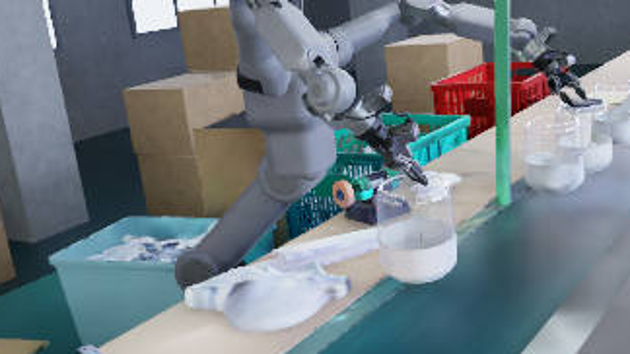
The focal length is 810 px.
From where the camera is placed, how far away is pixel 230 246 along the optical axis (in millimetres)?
2382

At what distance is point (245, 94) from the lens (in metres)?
2.17

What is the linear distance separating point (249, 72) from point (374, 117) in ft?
1.47

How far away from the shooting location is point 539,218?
2084 millimetres

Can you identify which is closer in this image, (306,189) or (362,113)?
(362,113)

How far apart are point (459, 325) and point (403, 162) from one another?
0.36 metres

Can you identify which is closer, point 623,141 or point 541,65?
point 541,65

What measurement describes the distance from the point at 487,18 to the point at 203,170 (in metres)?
1.44

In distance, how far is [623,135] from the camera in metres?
2.70

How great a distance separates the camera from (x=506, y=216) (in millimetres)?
2132

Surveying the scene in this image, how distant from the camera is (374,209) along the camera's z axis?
2.19 meters

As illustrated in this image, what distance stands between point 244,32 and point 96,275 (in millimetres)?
1595

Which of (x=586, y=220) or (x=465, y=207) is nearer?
(x=586, y=220)

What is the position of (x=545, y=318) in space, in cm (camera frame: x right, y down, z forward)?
(44.0, 26.9, 152.0)

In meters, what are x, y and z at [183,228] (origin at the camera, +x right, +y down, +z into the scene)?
(-0.567, 0.224, 3.526)

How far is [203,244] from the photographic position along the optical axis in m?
2.43

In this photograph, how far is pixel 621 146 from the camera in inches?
106.31
